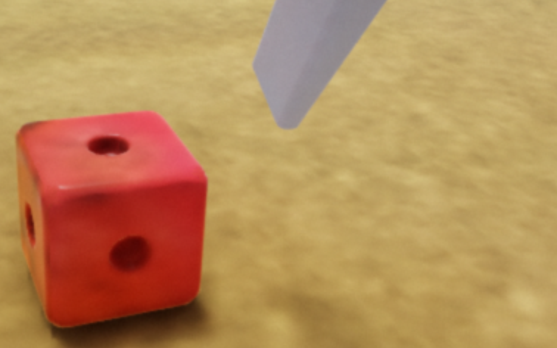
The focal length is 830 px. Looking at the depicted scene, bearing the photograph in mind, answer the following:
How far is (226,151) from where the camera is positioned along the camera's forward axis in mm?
249

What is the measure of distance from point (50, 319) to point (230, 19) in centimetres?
21.6

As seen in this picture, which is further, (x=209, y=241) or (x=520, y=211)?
(x=520, y=211)

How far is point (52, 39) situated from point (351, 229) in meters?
0.16

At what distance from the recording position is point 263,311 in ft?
0.60

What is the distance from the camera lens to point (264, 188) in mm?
232

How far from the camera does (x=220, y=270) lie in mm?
195

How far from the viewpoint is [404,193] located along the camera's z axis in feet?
0.78

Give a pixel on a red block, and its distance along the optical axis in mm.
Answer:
[78, 198], 155 mm

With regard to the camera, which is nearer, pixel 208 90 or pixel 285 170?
pixel 285 170

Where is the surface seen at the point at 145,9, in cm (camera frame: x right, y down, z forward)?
(-5.8, -7.2, 36.0)

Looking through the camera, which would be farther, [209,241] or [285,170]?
[285,170]

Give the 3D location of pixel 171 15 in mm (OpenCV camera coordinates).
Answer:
(-46, -68, 356)

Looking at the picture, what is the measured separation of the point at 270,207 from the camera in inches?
8.78

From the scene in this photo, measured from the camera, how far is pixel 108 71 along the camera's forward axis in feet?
0.97

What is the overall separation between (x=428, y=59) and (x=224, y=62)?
0.08 metres

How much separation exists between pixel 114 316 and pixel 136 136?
3.8 cm

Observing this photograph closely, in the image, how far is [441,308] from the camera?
0.627 ft
